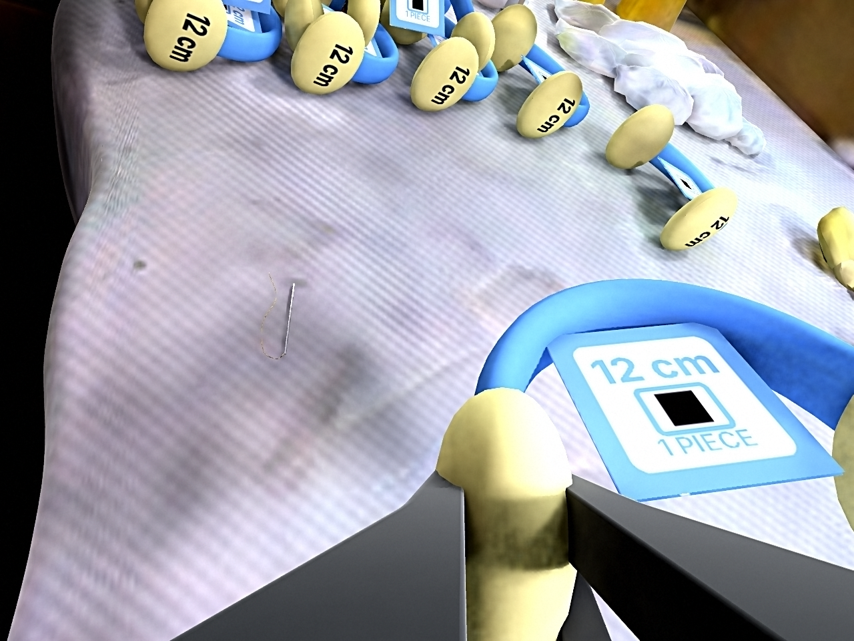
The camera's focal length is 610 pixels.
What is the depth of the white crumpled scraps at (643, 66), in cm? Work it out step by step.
True size ~ 18.9 cm
Edges: (556, 23), (741, 115)
Size in the image = sqrt((741 - 556)**2 + (115 - 23)**2) = 207 px
Distance = focal length * true size / size in the image = 610 * 18.9 / 207 = 55.7 cm
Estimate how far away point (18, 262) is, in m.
0.62
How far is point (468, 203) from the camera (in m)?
0.37
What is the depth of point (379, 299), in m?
0.30
